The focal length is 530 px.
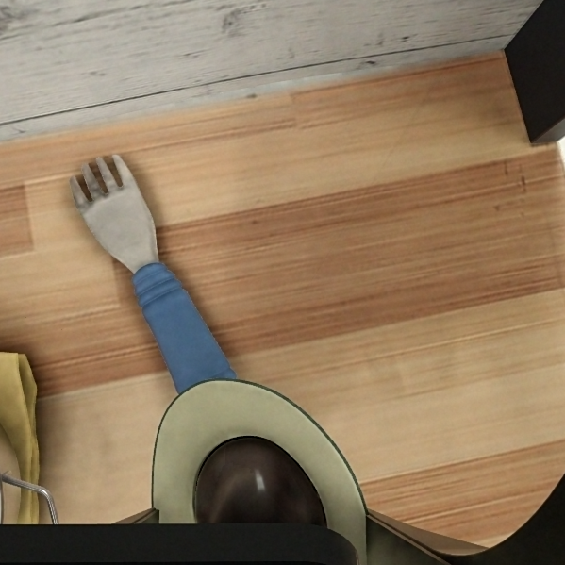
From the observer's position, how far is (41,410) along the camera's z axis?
0.213 metres

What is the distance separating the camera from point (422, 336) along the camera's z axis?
8.80 inches

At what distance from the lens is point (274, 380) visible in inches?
8.60

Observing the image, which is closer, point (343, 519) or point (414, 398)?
point (343, 519)

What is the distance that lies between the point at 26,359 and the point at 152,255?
0.066 meters

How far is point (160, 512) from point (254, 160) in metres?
0.146

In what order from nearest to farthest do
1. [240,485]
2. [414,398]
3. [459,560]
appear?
[459,560], [240,485], [414,398]

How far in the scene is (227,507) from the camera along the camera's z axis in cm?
13.1

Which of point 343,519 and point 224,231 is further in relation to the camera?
point 224,231

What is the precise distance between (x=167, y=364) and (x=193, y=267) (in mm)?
42

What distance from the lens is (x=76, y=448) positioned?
211 mm

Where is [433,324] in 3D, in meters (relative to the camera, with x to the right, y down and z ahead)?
(0.064, 0.018, 0.224)

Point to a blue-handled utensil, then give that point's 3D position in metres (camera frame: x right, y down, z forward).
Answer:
[179,341], at (-0.041, 0.023, 0.208)

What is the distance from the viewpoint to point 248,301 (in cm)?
22.2

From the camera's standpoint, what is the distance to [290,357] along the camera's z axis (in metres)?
0.220

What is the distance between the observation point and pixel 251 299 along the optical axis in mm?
222

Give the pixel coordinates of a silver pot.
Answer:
(5,490)

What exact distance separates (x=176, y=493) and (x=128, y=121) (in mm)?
159

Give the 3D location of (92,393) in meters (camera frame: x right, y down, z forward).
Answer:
(-0.077, 0.045, 0.214)
